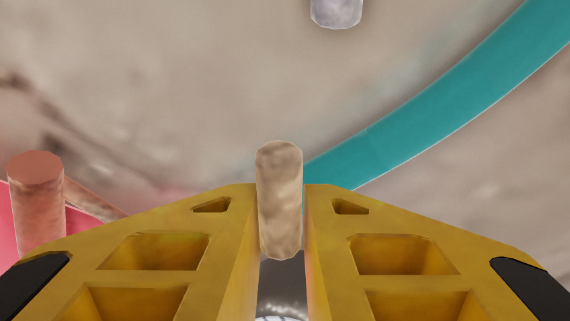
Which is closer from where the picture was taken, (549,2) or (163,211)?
(163,211)

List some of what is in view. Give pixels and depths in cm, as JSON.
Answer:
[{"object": "small beige cylinder", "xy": [277, 166], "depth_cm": 7.0}, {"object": "teal hose", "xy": [568, 17], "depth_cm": 11.1}]

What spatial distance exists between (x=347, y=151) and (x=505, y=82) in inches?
1.92

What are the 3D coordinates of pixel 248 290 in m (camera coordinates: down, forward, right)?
(0.019, 0.068, -0.005)

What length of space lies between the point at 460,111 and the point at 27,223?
0.125 metres

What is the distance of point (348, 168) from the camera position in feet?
0.471

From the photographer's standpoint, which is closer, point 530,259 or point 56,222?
point 530,259

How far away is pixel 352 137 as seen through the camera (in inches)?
5.79

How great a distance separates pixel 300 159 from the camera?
0.235 feet

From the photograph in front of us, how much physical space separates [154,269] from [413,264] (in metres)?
0.036

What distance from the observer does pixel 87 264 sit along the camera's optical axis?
2.09 inches

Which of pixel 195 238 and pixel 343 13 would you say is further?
pixel 343 13

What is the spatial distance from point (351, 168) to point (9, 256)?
0.378 feet

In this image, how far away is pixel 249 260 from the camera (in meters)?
0.069

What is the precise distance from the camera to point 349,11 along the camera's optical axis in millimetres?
114

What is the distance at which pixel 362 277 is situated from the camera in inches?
1.98

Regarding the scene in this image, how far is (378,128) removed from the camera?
0.460 feet

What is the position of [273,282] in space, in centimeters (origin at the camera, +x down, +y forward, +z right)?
(4.7, 17.6, -0.4)
